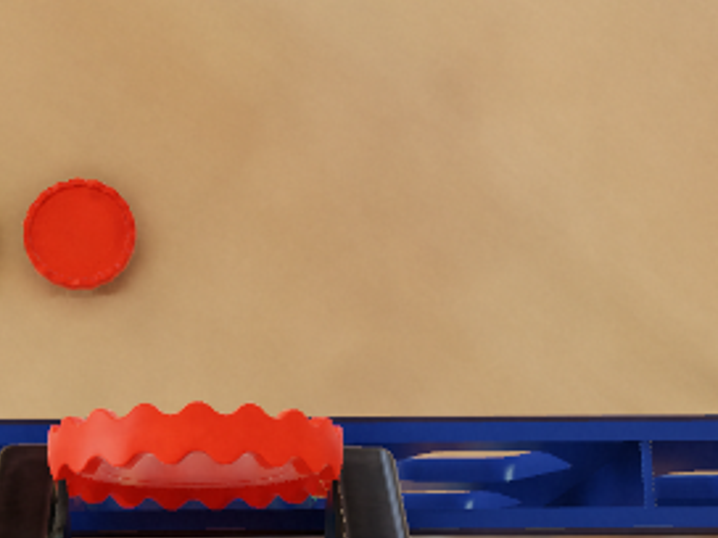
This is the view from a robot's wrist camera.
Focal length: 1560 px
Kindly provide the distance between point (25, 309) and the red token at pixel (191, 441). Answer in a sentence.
The estimated distance from the red token at pixel (191, 441) to point (25, 309) is 29.1cm.
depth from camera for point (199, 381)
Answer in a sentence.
Along the camera's viewing axis, point (199, 381) is 43.1cm out.
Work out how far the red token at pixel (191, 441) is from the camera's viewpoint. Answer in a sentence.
As far as I can tell, the red token at pixel (191, 441) is 15.2cm from the camera.
